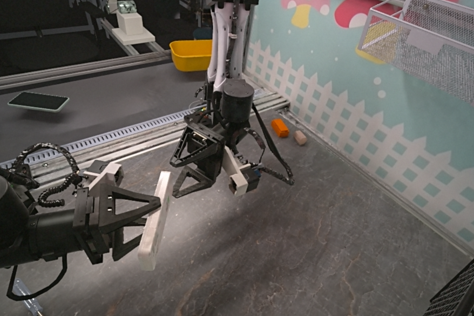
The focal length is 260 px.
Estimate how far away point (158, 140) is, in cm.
75.7
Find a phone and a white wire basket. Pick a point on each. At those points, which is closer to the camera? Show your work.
Phone: pixel (47, 105), depth ≈ 79.4 cm
White wire basket: pixel (423, 41), depth ≈ 45.6 cm
Depths: 45.6 < 79.4
Closer to the camera: white wire basket
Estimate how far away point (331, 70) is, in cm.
80.3
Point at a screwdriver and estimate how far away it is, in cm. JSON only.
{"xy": [35, 310], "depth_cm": 41.3}
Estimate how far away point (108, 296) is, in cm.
45.1
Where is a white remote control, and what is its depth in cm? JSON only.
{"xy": [160, 217], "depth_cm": 35.5}
